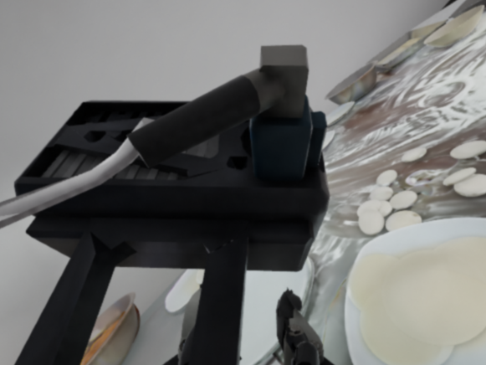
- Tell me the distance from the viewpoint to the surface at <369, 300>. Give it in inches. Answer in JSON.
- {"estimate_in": 10.5}
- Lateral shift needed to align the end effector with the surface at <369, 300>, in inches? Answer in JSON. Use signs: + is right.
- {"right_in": 4.9}
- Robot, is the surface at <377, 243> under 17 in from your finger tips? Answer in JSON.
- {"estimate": true}
